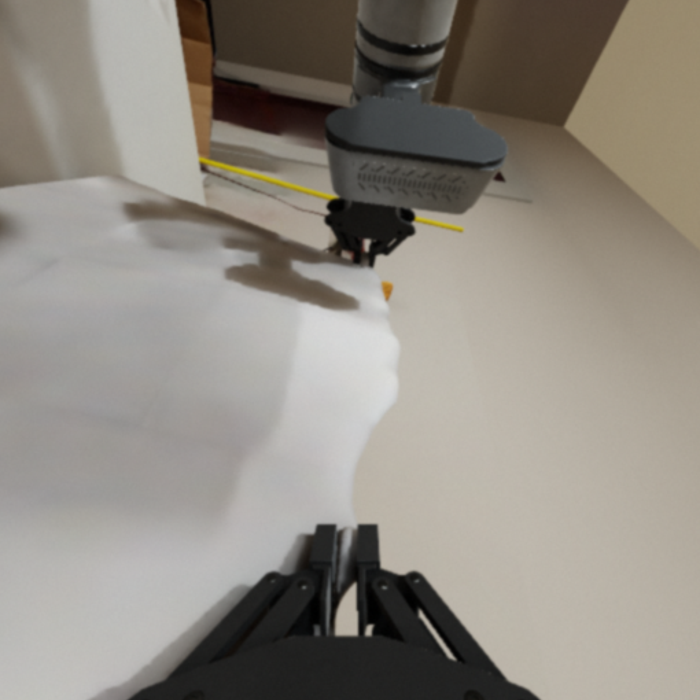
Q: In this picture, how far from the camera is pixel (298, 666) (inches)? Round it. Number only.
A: 4
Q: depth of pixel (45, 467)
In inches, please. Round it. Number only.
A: 6
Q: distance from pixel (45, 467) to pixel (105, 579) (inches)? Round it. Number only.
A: 2
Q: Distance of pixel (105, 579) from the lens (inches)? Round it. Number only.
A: 5
